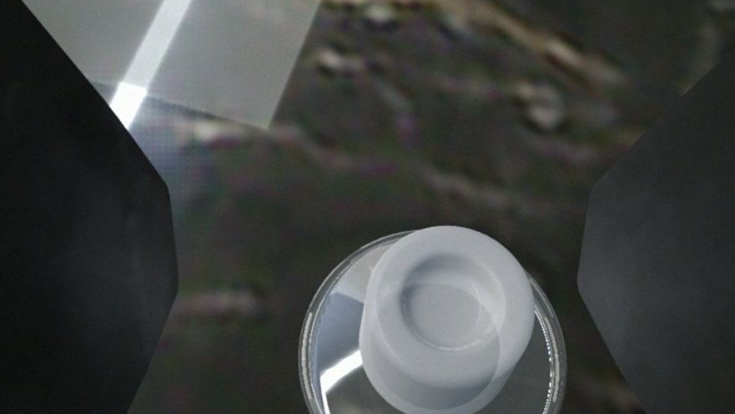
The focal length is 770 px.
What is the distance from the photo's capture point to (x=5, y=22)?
41 millimetres

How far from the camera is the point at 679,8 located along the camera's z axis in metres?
0.139

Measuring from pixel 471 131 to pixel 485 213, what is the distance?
15mm

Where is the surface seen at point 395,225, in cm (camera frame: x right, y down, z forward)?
(0.5, 0.3, 12.2)

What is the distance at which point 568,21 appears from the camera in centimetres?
13.8

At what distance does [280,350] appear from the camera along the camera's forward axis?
11.4cm

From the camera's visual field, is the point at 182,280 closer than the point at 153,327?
No

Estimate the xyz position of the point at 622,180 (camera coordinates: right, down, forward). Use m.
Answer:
(0.022, -0.002, 0.067)

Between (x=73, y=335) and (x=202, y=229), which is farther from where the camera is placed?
(x=202, y=229)

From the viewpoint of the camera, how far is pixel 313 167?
0.126 metres

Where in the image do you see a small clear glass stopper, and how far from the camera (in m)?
(408,355), 0.082 m

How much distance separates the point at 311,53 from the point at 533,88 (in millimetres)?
39

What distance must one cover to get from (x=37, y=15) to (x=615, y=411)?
0.390 feet

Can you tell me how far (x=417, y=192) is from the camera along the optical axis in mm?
125

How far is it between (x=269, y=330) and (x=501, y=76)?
5.9 centimetres

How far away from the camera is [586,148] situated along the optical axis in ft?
0.420

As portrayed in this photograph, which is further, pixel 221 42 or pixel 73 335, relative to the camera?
pixel 221 42

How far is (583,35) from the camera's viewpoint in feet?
0.450
